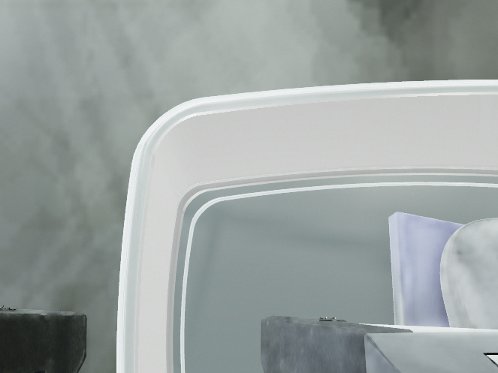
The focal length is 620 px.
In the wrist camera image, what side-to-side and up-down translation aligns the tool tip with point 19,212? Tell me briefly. Approximately 2.6 inches to the left and 0.1 inches up.
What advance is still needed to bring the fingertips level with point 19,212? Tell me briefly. 4.1 inches or so.
